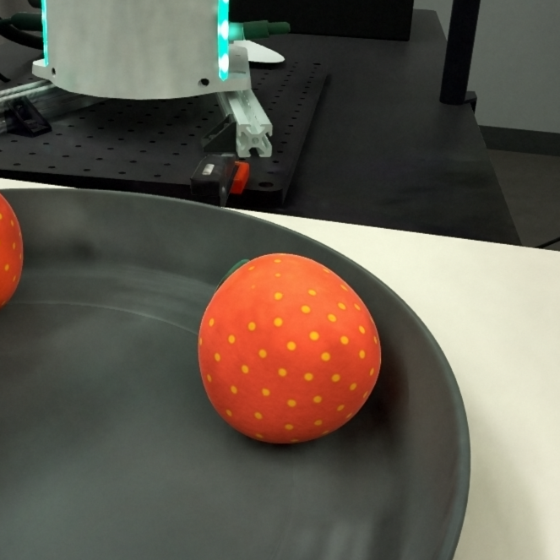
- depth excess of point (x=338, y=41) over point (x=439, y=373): 36.5 inches
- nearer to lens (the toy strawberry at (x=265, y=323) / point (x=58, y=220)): The toy strawberry at (x=265, y=323)
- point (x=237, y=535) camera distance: 6.8 inches
